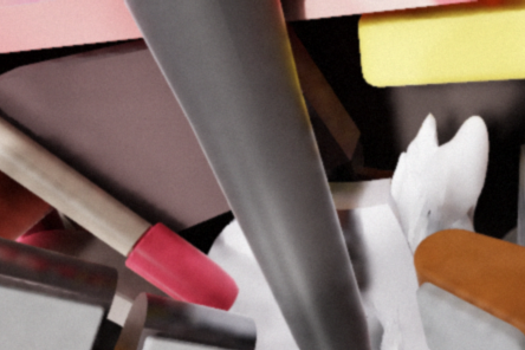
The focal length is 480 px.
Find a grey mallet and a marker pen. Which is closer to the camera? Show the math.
Grey mallet: pixel (234, 72), depth ≈ 7.3 cm
Marker pen: pixel (86, 212), depth ≈ 12.6 cm
Compare the depths: 7.3 < 12.6
Answer: grey mallet
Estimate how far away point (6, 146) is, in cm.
12.1
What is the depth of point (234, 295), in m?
0.136
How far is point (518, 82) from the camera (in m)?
0.148
